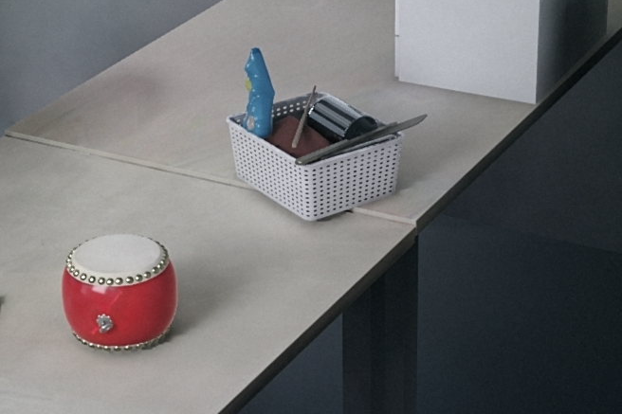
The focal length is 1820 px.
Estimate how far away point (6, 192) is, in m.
2.602
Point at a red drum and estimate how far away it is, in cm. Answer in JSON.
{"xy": [107, 297], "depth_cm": 213.9}
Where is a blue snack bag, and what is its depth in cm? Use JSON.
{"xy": [257, 108], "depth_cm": 252.5}
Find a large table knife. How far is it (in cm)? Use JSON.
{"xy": [383, 133], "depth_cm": 251.1}
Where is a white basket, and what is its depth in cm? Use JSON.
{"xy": [234, 118], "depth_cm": 259.2}
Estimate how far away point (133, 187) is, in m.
2.608
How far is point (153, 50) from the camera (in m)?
3.083
